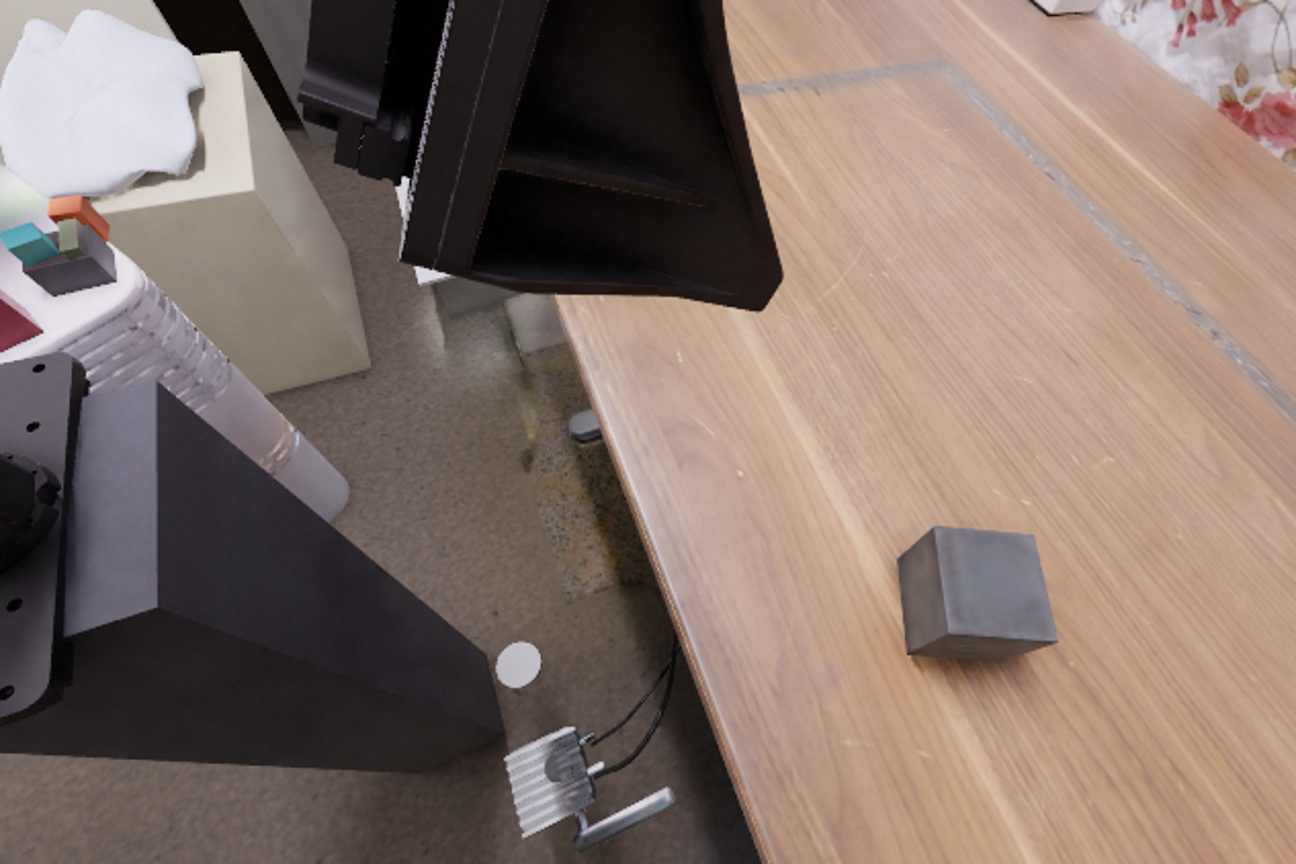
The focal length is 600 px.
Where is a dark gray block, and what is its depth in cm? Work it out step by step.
Location: (948, 578)
Edge pixels: (901, 600), (1045, 585)
Apparent span = sqrt((1045 - 901)^2 + (600 - 585)^2) = 145 px
Physical span: about 7.1 cm
Distance from the camera = focal length * physical span / apparent span = 600 * 7.1 / 145 = 29.4 cm
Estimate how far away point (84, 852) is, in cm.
88.7
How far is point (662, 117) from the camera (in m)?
0.113
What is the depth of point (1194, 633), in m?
0.342
